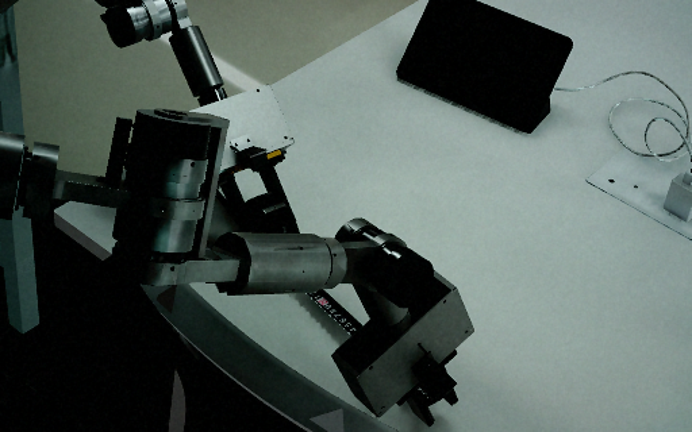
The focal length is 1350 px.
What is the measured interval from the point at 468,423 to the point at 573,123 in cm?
62.0

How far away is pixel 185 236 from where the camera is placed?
1054mm

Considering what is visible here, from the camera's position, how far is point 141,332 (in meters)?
2.62

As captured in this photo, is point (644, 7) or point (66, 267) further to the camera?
point (66, 267)

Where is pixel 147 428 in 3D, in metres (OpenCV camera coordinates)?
(-0.357, 0.384, 2.443)

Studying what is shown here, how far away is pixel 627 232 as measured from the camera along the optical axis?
1819mm

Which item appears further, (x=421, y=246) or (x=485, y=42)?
(x=485, y=42)

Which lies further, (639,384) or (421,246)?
(421,246)

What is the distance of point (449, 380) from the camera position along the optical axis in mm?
1429

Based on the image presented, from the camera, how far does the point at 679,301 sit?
1726 mm

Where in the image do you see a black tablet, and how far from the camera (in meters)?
[518, 54], 1.976 meters

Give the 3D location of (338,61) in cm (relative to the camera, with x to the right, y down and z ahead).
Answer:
(-1.1, -23.6, 206.2)

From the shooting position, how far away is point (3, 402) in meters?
2.05

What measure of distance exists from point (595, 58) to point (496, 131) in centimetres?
27.2

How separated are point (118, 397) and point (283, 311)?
93.5 centimetres

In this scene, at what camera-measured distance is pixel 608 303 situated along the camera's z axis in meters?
1.71

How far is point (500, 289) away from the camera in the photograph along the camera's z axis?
171.3 centimetres

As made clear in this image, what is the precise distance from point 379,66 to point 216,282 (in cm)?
100.7
